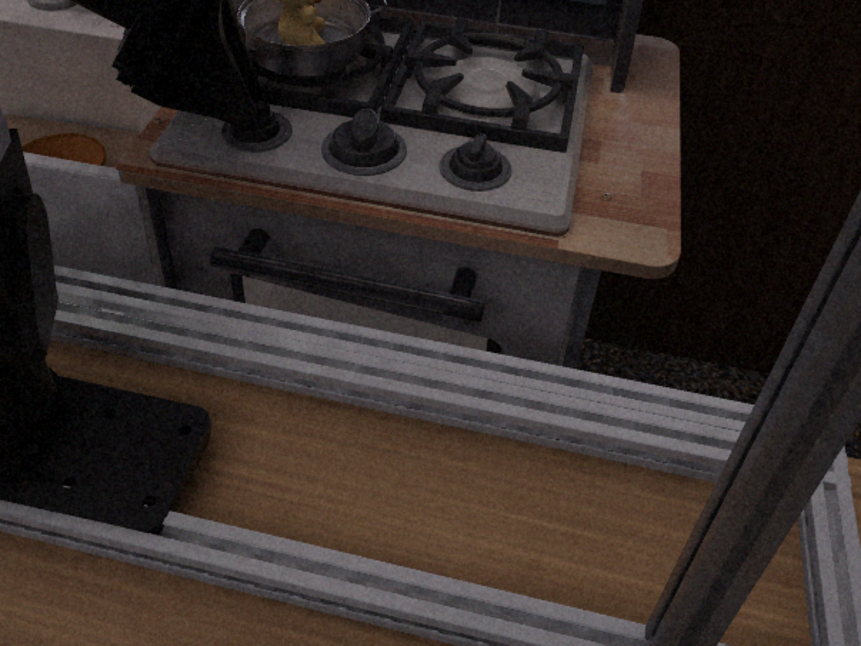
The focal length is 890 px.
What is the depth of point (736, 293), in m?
1.105
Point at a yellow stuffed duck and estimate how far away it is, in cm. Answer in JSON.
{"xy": [299, 27], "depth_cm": 64.8}
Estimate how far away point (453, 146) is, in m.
0.627
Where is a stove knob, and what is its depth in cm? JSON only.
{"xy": [267, 129], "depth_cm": 61.8}
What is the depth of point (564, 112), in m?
0.648
